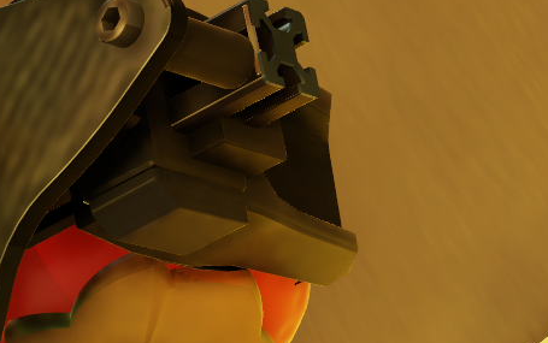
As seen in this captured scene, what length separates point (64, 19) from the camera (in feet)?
1.353

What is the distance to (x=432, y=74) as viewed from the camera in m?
0.542

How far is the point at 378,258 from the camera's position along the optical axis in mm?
542

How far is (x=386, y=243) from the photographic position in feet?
1.778

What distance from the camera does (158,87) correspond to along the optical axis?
424mm

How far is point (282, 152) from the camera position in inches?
16.88

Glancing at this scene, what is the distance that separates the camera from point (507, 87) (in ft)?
1.747

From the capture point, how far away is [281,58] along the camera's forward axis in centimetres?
41.9

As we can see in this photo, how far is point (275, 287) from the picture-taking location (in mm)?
457
